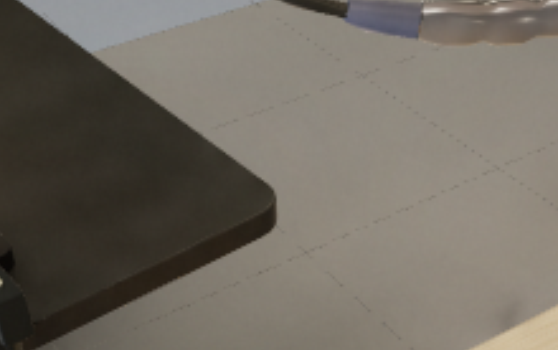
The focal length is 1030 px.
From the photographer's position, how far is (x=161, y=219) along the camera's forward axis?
0.607 meters

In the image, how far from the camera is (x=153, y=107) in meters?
0.711

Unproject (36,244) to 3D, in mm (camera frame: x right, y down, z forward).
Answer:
(-136, 40, 593)

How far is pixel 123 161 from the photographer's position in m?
0.659

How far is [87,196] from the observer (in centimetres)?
62.9

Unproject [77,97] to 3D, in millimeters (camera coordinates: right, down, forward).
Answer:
(-137, -52, 727)

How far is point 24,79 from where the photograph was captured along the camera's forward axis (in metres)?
0.750

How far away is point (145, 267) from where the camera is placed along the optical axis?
0.571 meters

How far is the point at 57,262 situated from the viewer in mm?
579

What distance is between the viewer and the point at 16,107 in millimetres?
719

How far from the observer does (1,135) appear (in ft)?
2.264
